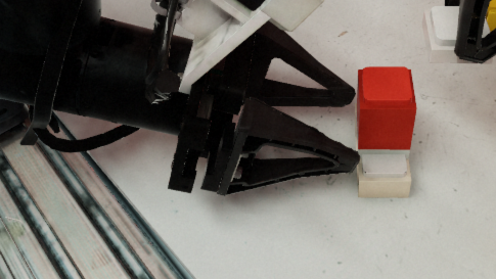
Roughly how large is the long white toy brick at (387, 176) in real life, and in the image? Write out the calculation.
Physical size ~ 3.3 cm
Opposite edges: (356, 176), (411, 176)
Size in pixels = 411 - 356 = 55 px
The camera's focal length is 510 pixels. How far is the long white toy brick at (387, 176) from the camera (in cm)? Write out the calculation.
Depth = focal length * physical size / size in pixels = 510 * 3.3 / 55 = 30.6 cm
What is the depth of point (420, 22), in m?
0.442
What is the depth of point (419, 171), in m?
0.336
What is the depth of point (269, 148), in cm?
35.5
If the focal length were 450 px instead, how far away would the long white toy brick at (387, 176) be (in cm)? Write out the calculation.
Depth = focal length * physical size / size in pixels = 450 * 3.3 / 55 = 27.0 cm
